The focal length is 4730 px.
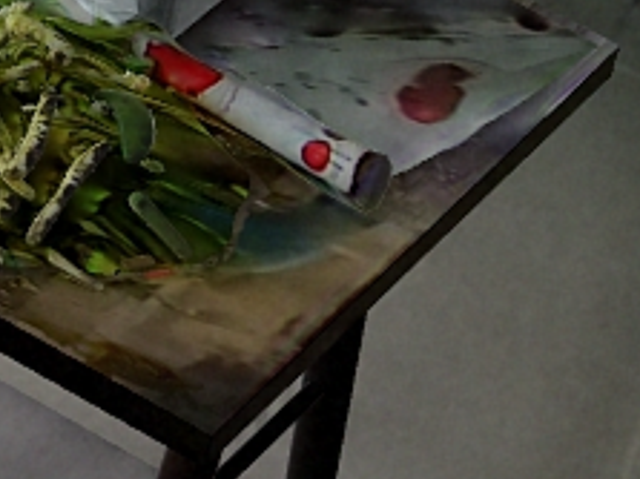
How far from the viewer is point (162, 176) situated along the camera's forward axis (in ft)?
11.141

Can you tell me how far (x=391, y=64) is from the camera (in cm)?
358.0

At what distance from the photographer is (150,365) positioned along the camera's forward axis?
326.8 cm

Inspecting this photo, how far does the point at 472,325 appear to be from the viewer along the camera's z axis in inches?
157.74

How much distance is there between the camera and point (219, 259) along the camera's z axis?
11.057 feet

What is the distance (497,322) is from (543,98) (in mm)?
436

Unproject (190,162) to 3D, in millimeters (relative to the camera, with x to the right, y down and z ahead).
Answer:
(-94, -56, 3427)

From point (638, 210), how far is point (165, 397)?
72.2cm

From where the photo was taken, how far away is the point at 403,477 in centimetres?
413.2

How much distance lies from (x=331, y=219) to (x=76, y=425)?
926 mm

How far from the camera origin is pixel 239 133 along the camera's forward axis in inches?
136.51

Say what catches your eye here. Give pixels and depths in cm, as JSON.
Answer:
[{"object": "white sheet", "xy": [297, 41], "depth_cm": 358.2}]

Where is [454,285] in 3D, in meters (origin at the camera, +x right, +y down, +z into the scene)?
(0.114, 0.039, 3.995)

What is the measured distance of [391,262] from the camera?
340.6cm
